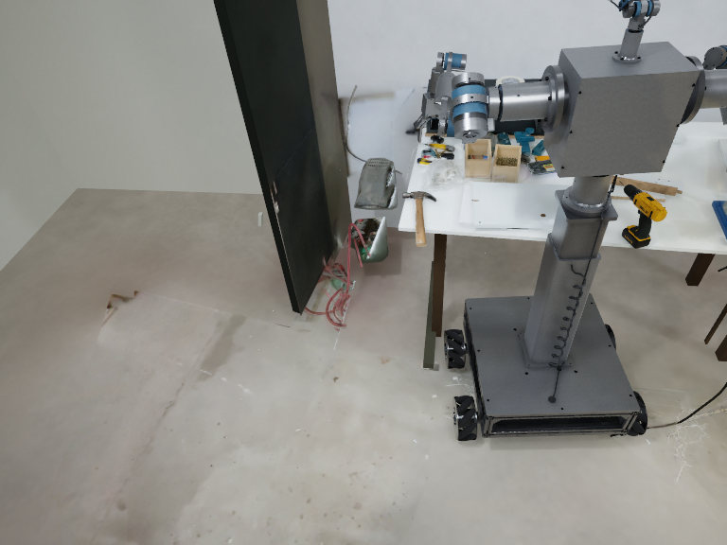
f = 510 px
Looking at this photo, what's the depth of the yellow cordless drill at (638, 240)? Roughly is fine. 1.7m
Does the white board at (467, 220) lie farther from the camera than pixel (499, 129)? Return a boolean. False
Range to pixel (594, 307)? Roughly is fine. 2.2m
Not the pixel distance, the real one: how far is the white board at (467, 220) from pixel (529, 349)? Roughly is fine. 0.6m
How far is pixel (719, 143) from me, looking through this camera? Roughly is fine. 2.1m
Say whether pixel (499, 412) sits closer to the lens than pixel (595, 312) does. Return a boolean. True
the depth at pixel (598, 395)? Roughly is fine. 1.9m
